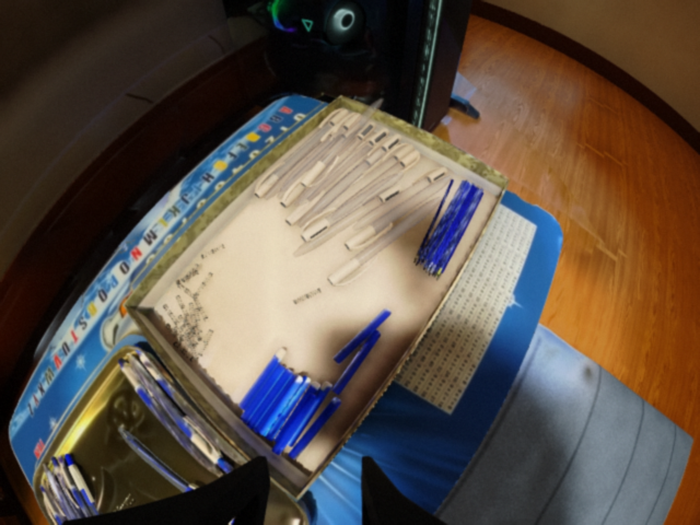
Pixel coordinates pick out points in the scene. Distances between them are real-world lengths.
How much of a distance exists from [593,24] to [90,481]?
6.575 ft

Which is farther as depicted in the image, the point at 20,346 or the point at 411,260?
the point at 20,346

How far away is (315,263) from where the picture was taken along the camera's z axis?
0.851 feet

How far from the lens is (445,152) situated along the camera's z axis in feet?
0.952

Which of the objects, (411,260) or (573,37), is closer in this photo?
(411,260)

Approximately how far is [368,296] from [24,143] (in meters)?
0.668

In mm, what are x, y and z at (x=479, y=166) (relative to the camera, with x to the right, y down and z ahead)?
(127, -94, 274)

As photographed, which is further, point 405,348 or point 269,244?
point 269,244

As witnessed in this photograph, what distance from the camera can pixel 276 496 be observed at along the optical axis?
6.90 inches

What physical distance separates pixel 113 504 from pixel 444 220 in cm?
41.1

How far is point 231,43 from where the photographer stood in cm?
59.4

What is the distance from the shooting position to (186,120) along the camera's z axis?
0.626 metres

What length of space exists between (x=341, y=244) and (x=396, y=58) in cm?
61.4

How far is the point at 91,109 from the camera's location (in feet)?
1.332

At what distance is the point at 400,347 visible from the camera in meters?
0.228

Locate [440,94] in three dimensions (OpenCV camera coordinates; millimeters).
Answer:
(191, -356, 568)

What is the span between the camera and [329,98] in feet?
1.844
